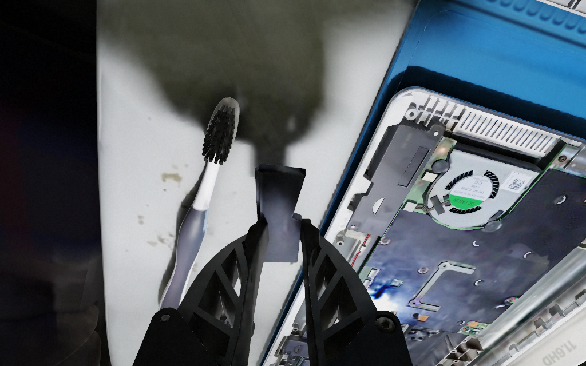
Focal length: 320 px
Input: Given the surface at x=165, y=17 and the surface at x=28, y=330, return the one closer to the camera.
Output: surface at x=165, y=17
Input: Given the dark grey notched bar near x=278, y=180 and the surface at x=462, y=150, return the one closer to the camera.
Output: dark grey notched bar near x=278, y=180
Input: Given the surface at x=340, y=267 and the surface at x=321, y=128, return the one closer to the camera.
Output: surface at x=340, y=267
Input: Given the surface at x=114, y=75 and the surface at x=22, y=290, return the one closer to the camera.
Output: surface at x=114, y=75
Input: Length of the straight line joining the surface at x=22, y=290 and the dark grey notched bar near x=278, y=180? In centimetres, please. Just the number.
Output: 71.0
